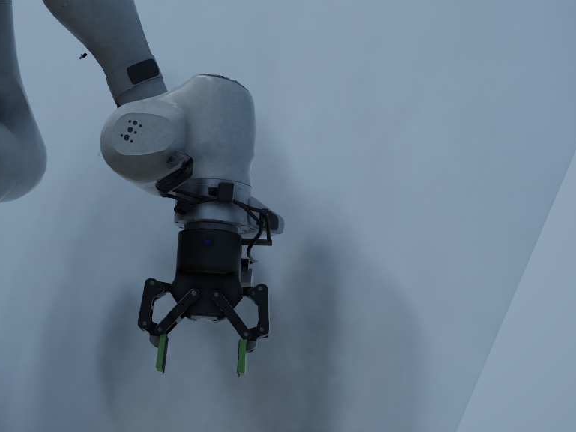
1. Between point <43, 78> and point <320, 333>, which is further from where the shot was taken?
Point <43, 78>
2. Estimate depth: point <131, 208>. Report lengths in feet.
12.6 ft
3. What's the camera's distance to point <301, 61> (feet)?
11.9 ft
